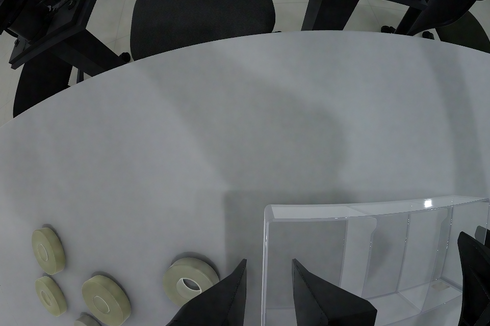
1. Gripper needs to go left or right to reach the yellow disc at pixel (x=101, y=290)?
left
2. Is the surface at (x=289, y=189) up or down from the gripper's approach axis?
up
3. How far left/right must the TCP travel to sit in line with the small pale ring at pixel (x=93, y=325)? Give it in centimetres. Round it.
left: 21
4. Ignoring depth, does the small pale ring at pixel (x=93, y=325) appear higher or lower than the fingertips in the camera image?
Lower
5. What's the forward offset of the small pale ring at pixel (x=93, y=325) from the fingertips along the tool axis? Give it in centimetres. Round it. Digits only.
3
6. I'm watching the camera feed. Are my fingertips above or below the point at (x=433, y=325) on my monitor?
Above
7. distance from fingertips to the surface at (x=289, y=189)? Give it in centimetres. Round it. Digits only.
7
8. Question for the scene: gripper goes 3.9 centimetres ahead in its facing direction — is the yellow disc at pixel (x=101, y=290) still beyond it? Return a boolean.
False
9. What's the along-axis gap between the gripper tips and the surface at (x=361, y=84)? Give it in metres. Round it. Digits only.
0.02
